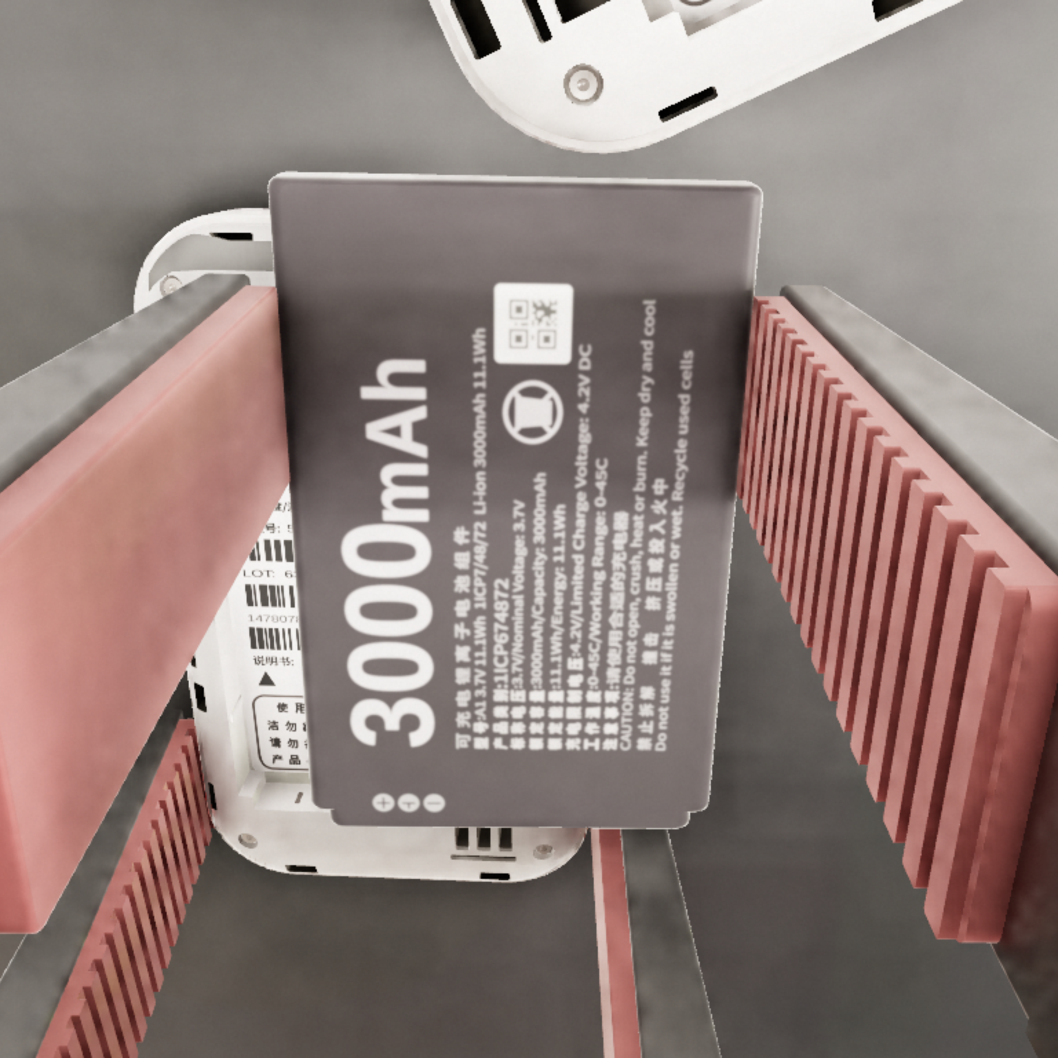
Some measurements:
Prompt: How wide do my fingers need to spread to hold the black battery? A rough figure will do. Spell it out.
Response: five centimetres

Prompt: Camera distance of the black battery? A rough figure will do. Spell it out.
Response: thirteen centimetres

